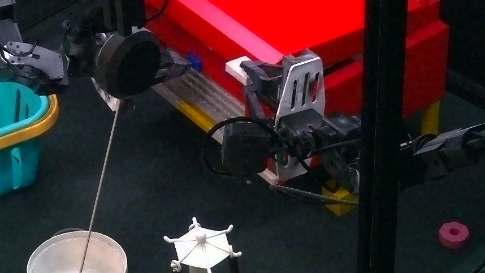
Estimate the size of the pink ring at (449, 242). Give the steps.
Real span ≈ 3.6 cm
Opposite edges: (439, 238), (469, 232)
Span in the image = √((469 - 439)² + (238 - 232)²) = 31 px
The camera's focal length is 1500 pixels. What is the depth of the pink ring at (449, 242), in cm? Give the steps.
Depth = focal length · real span / span in the image = 1500 · 3.6 / 31 = 174.2 cm
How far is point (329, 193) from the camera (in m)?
1.860
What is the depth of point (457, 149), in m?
1.394
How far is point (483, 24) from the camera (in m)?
1.987
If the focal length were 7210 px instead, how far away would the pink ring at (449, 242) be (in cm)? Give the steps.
Depth = focal length · real span / span in the image = 7210 · 3.6 / 31 = 837.3 cm
